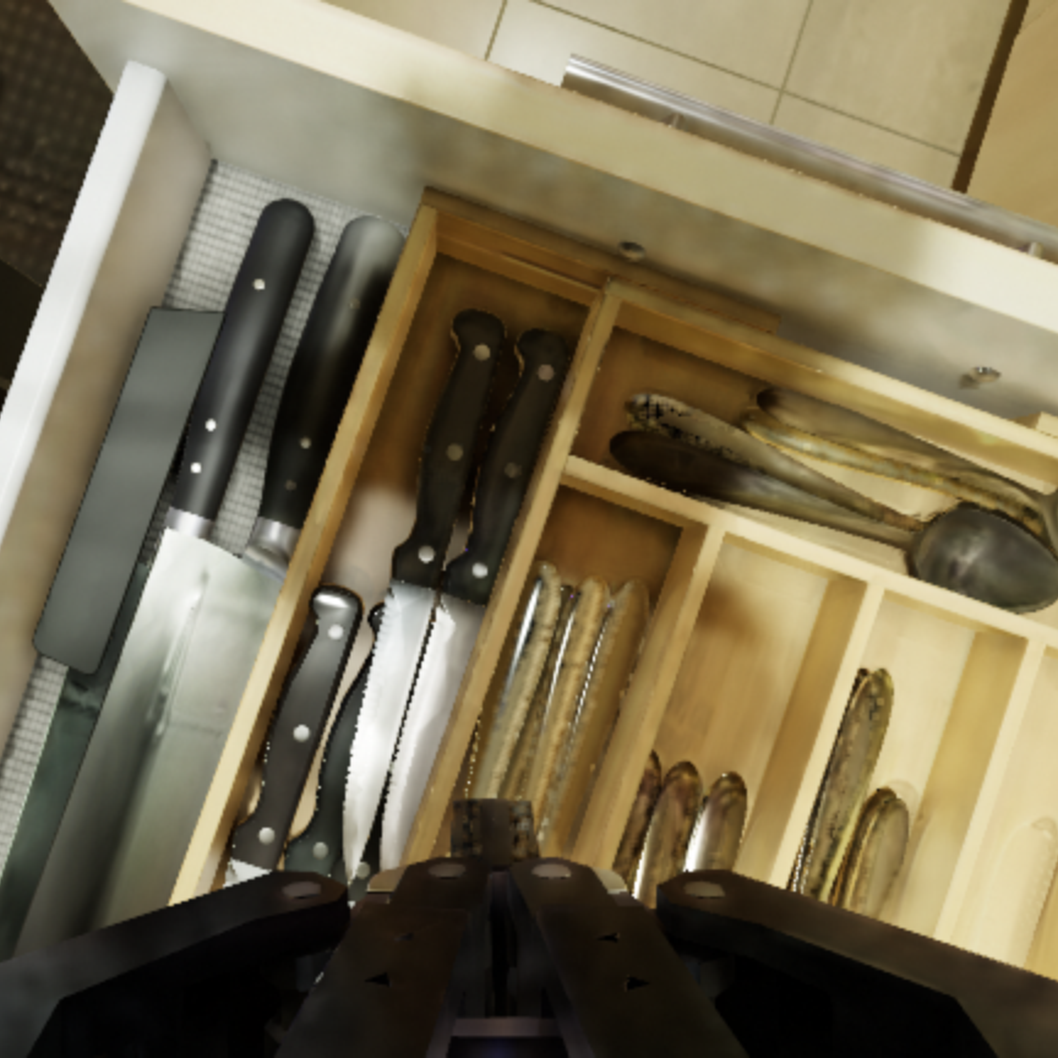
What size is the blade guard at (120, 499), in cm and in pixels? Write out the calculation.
Physical size: about 13.9 cm
Opposite edges: (62, 663), (189, 308)
Size in the image = sqrt((189 - 62)^2 + (663 - 308)^2) = 377 px
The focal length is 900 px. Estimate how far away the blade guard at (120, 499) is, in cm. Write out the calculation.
Depth = focal length * physical size / size in the image = 900 * 13.9 / 377 = 33.2 cm
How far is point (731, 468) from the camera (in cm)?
33.0
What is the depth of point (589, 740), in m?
0.330
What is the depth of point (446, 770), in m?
0.301
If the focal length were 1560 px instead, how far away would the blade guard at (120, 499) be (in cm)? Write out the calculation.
Depth = focal length * physical size / size in the image = 1560 * 13.9 / 377 = 57.5 cm
